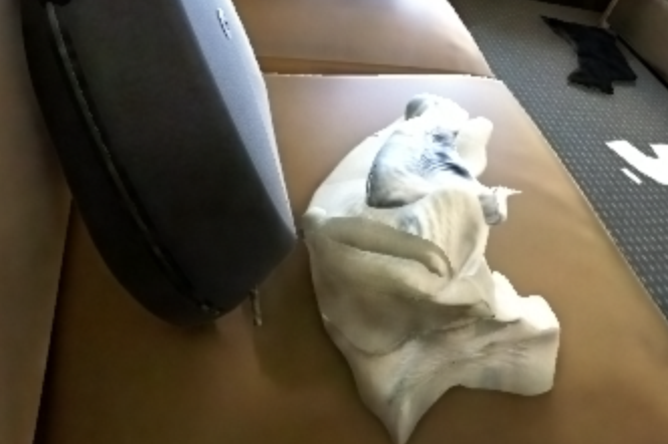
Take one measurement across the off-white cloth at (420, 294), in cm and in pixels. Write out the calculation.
Real span ~ 20.1 cm
Edge pixels: (340, 162), (476, 387)
Span in pixels = sqrt((476 - 340)**2 + (387 - 162)**2) = 263 px
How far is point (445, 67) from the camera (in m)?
0.732
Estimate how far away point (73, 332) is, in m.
0.375
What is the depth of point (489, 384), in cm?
37.1
